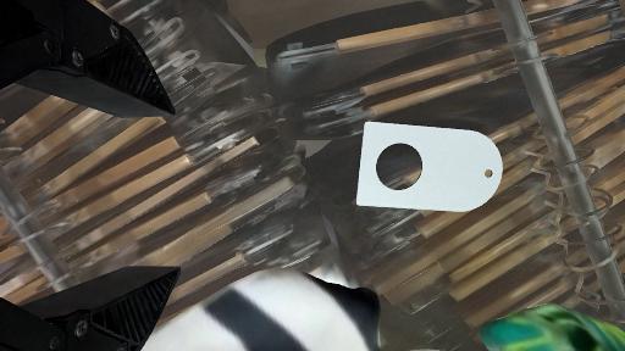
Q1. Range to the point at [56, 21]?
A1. 4.3 inches

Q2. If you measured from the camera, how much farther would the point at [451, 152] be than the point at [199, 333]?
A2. 1.2 inches

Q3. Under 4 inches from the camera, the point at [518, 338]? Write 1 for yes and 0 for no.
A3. 0

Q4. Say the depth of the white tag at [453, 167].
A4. 9.3 inches

